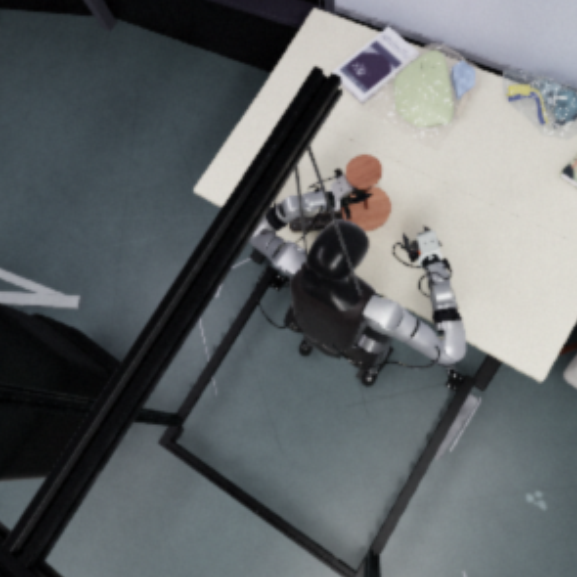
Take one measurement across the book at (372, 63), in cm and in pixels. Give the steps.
True size ≈ 24.9 cm
Opposite edges: (347, 89), (399, 37)
Size in pixels = sqrt((399 - 347)^2 + (89 - 37)^2) = 74 px
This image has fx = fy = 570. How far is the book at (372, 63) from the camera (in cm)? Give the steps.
Depth = focal length * true size / size in pixels = 570 * 24.9 / 74 = 191.8 cm
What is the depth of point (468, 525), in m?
2.152
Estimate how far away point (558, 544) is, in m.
2.075
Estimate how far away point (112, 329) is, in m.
2.680
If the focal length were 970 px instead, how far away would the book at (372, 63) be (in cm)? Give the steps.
Depth = focal length * true size / size in pixels = 970 * 24.9 / 74 = 326.4 cm
